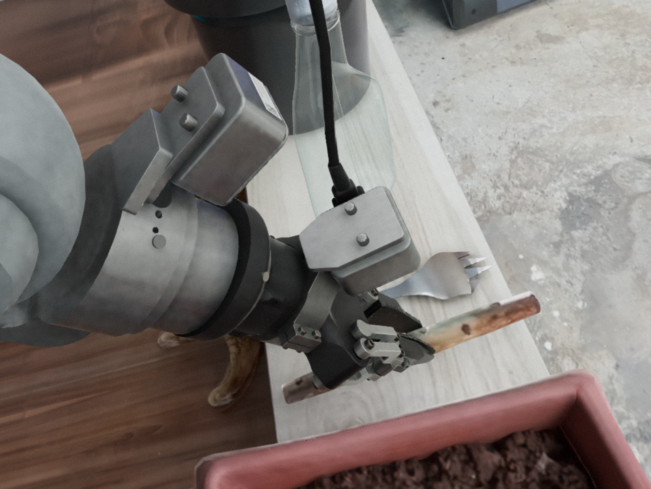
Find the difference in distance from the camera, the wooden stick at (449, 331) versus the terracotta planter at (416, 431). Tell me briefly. About 5.7 in.
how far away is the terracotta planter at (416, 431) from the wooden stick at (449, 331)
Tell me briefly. ~6.1 in
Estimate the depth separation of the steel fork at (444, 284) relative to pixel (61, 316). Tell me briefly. About 9.7 in further away.
